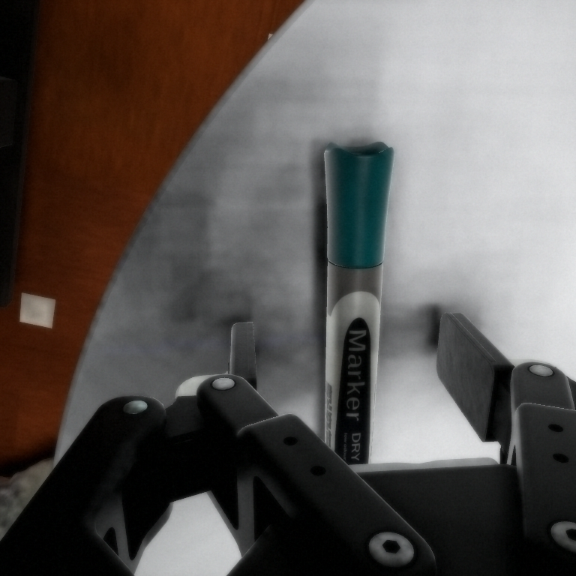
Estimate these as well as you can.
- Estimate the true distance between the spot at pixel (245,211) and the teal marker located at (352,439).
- 0.08 meters
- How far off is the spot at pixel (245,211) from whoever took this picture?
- 0.16 meters
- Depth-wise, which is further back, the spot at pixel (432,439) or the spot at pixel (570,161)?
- the spot at pixel (432,439)
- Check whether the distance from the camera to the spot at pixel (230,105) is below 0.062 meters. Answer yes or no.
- no
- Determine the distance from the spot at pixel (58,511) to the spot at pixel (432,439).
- 0.14 meters
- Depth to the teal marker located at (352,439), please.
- 0.17 meters
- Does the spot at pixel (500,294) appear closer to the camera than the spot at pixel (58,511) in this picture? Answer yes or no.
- no
